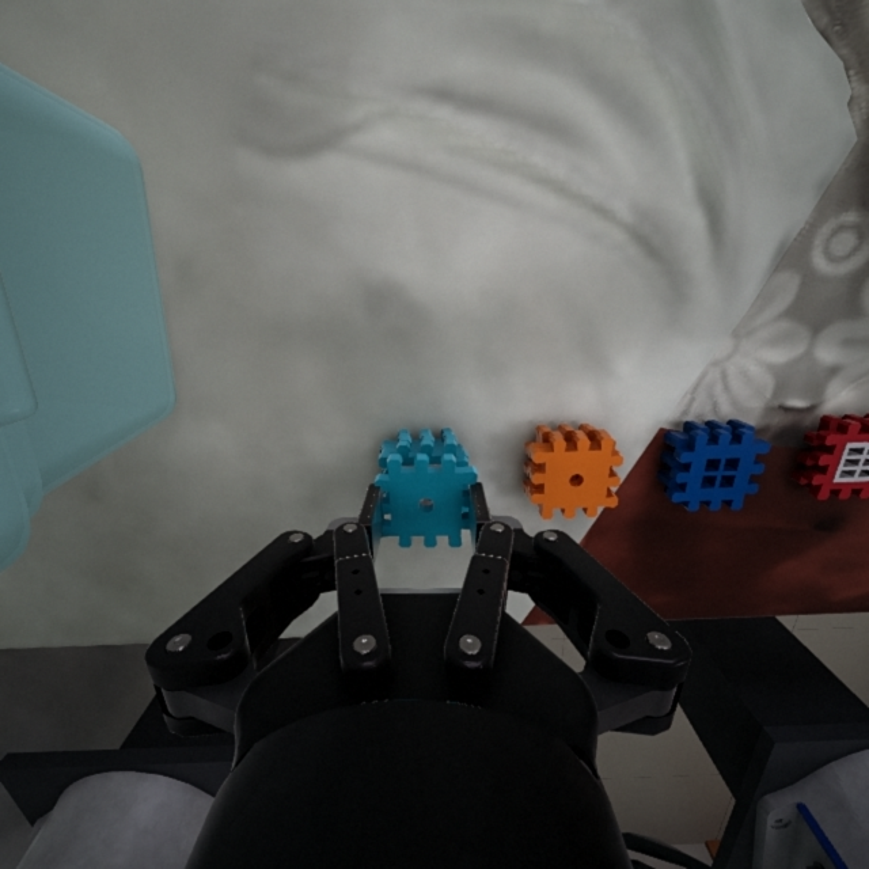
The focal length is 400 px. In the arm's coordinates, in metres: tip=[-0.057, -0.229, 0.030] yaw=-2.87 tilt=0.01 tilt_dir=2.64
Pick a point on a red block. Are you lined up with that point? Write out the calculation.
Red block: pixel (835, 486)
Spot straight below the gripper: (426, 480)
Gap right in the picture: about 0.240 m
Gap up in the picture: about -0.014 m
Picture right, in the arm's axes = (cos(yaw), sin(yaw)) = (cos(-2.87), sin(-2.87)) = (-0.963, -0.268)
Picture up, in the arm's axes = (-sin(yaw), cos(yaw)) = (0.268, -0.963)
Move = gap right * picture right + gap up * picture up = 0.240 * (-0.963, -0.268) + (-0.014) * (0.268, -0.963) = (-0.235, -0.051) m
Target = tip + move = (-0.057, -0.229) + (-0.235, -0.051) = (-0.292, -0.280) m
Distance to move = sqrt((-0.235)^2 + (-0.051)^2) = 0.240 m
Lined up (within 0.02 m)? 0.240 >= 0.02, so no
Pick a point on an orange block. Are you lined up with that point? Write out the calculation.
Orange block: pixel (557, 463)
Spot straight below the gripper: (426, 480)
Gap right in the picture: about 0.070 m
Gap up in the picture: about 0.009 m
Picture right, in the arm's axes = (cos(yaw), sin(yaw)) = (cos(-2.87), sin(-2.87)) = (-0.963, -0.268)
Picture up, in the arm's axes = (-sin(yaw), cos(yaw)) = (0.268, -0.963)
Move = gap right * picture right + gap up * picture up = 0.070 * (-0.963, -0.268) + 0.009 * (0.268, -0.963) = (-0.065, -0.027) m
Target = tip + move = (-0.057, -0.229) + (-0.065, -0.027) = (-0.122, -0.256) m
Distance to move = sqrt((-0.065)^2 + (-0.027)^2) = 0.070 m
Lined up (within 0.02 m)? 0.070 >= 0.02, so no
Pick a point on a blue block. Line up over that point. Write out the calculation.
Blue block: pixel (717, 447)
Spot straight below the gripper: (426, 480)
Gap right in the picture: about 0.159 m
Gap up in the picture: about 0.015 m
Picture right, in the arm's axes = (cos(yaw), sin(yaw)) = (cos(-2.87), sin(-2.87)) = (-0.963, -0.268)
Picture up, in the arm's axes = (-sin(yaw), cos(yaw)) = (0.268, -0.963)
Move = gap right * picture right + gap up * picture up = 0.159 * (-0.963, -0.268) + 0.015 * (0.268, -0.963) = (-0.149, -0.057) m
Target = tip + move = (-0.057, -0.229) + (-0.149, -0.057) = (-0.206, -0.286) m
Distance to move = sqrt((-0.149)^2 + (-0.057)^2) = 0.160 m
Already lined up (within 0.02 m)? 0.160 >= 0.02, so no
